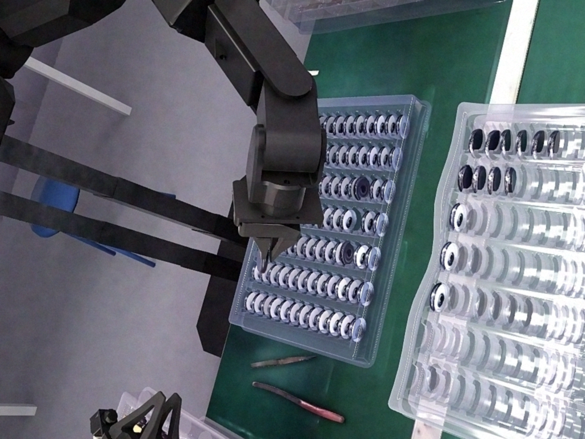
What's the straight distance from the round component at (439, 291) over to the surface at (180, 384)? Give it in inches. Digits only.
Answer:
63.3
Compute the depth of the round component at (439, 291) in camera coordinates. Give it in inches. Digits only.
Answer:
29.2
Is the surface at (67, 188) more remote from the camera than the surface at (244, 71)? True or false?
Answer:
true
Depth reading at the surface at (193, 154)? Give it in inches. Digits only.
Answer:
96.5
